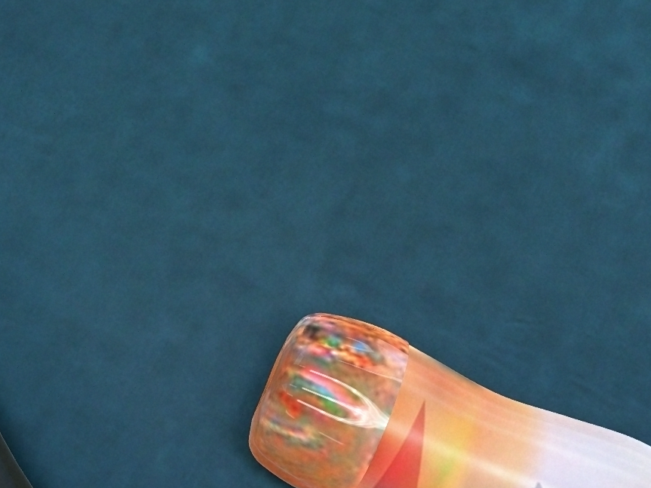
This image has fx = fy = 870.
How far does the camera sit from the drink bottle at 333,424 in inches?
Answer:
11.6 in
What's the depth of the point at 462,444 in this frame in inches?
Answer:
11.9 in
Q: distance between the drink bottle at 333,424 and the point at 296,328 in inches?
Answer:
1.6 in
